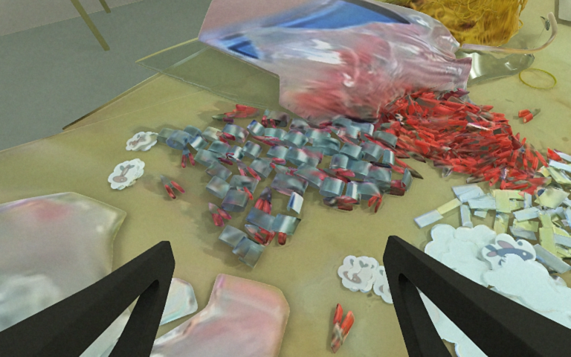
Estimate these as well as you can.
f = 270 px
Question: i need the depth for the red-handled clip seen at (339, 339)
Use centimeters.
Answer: 23.1 cm.

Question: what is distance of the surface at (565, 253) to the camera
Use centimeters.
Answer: 25.1 cm.

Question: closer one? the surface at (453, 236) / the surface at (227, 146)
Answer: The surface at (453, 236).

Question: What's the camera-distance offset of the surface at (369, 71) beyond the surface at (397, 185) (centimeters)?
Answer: 5.6 cm.

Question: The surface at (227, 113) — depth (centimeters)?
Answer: 39.0 cm.

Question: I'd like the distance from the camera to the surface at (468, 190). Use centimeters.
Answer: 30.1 cm.

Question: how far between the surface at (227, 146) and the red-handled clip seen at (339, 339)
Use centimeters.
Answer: 25.2 cm.

